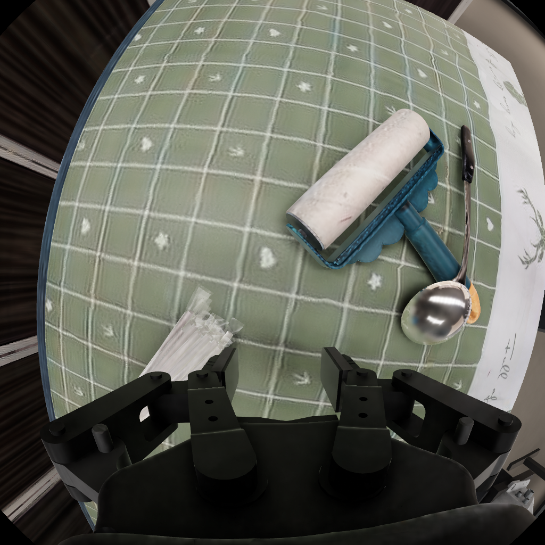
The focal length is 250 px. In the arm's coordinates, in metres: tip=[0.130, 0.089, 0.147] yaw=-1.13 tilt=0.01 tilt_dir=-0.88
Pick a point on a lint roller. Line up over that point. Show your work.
Lint roller: at (337, 188)
Spot straight below the gripper: (276, 331)
Error right in the picture ≈ 0.043 m
Error up in the picture ≈ 0.112 m
Picture right, in the arm's axes = (cos(yaw), sin(yaw)) = (cos(-1.13), sin(-1.13)) = (0.427, -0.904)
Picture up, in the arm's axes = (-sin(yaw), cos(yaw)) = (0.904, 0.427)
Move = error right · picture right + error up · picture up = 0.043 · (0.427, -0.904) + 0.112 · (0.904, 0.427) = (0.120, 0.009) m
Target = tip + move = (0.130, 0.089) + (0.120, 0.009) = (0.250, 0.098) m
Distance to move = √(0.120² + 0.009²) = 0.120 m
Already lined up (within 0.02 m)? 0.120 ≥ 0.02, so no
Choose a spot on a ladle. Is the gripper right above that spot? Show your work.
Ladle: at (452, 297)
Spot straight below the gripper: (276, 331)
Error right in the picture ≈ 0.146 m
Error up in the picture ≈ 0.031 m
Picture right, in the arm's axes = (cos(yaw), sin(yaw)) = (cos(-1.13), sin(-1.13)) = (0.427, -0.904)
Picture up, in the arm's axes = (-sin(yaw), cos(yaw)) = (0.904, 0.427)
Move = error right · picture right + error up · picture up = 0.146 · (0.427, -0.904) + 0.031 · (0.904, 0.427) = (0.090, -0.119) m
Target = tip + move = (0.130, 0.089) + (0.090, -0.119) = (0.220, -0.030) m
Distance to move = √(0.090² + (-0.119)²) = 0.149 m
Lined up (within 0.02 m)? 0.149 ≥ 0.02, so no
